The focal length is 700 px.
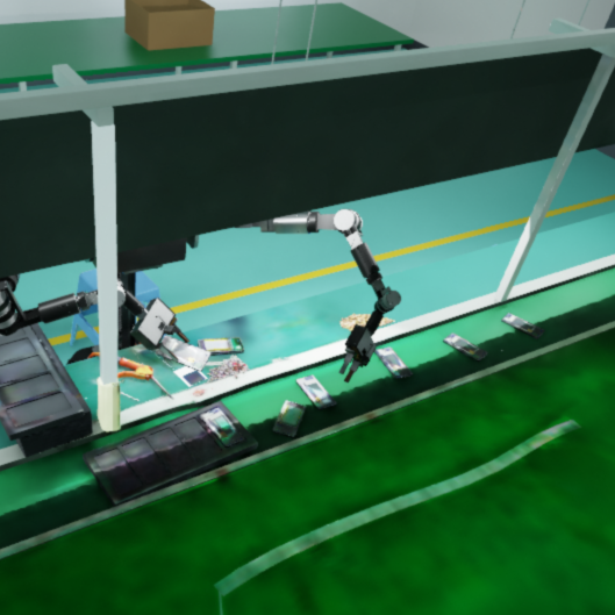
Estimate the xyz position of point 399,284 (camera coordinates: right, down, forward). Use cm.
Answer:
(39.1, -9.0, 316.8)

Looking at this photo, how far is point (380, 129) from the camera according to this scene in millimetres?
2309

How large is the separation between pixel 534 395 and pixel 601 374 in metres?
0.36

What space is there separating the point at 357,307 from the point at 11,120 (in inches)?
66.89

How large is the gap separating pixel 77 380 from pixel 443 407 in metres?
1.31

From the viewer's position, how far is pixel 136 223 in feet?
6.35

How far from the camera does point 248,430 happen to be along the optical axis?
2316 mm

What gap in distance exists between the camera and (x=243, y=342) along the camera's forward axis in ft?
8.72

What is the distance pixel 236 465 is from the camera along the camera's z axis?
7.071 feet

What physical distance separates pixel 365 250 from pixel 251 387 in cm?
62.6

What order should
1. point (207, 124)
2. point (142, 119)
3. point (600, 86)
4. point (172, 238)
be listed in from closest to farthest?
1. point (142, 119)
2. point (207, 124)
3. point (172, 238)
4. point (600, 86)

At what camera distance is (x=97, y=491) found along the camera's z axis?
1995mm

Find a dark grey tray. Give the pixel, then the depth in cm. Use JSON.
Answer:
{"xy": [144, 459], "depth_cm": 210.3}

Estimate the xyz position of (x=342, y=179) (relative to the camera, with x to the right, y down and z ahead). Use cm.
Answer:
(10.2, -39.7, 233.1)

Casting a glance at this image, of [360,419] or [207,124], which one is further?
[360,419]

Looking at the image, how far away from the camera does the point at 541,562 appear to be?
81.85 inches

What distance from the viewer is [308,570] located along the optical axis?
189.8 centimetres

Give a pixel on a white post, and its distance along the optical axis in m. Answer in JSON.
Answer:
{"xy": [105, 240], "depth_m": 1.755}

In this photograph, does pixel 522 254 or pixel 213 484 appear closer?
pixel 213 484
